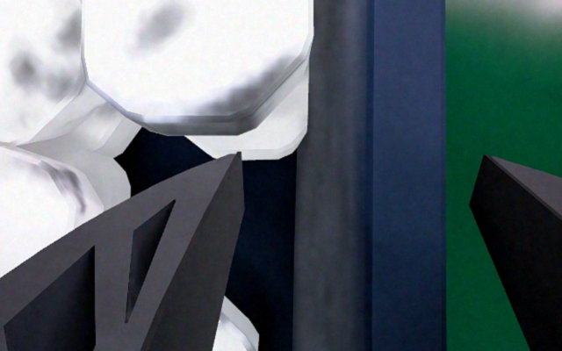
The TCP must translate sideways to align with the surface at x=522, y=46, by 6 cm right.
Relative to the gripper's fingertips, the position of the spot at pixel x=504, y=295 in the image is lower.
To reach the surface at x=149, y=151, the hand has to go left.
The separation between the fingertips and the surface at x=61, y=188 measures 6 cm.
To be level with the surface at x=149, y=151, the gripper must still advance 5 cm.
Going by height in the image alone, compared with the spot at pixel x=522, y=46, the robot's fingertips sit lower.
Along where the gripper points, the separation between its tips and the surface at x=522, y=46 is 8 cm.
